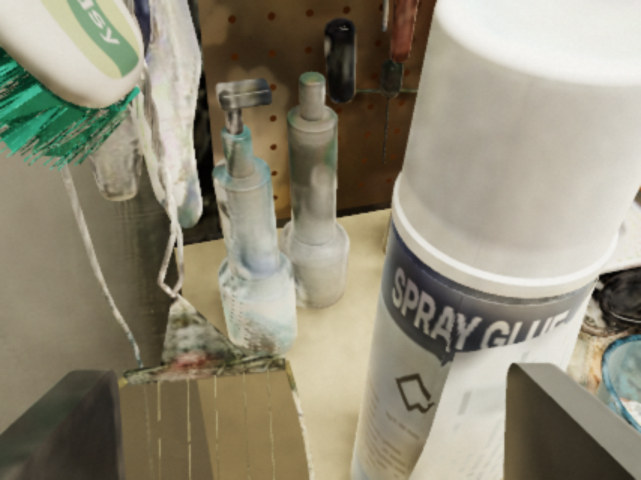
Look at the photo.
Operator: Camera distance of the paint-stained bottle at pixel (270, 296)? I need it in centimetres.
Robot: Maybe 32.4 centimetres.
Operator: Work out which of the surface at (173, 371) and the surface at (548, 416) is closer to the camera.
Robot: The surface at (548, 416) is in front.
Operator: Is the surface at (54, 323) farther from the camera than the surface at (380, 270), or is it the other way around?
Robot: I think the surface at (54, 323).
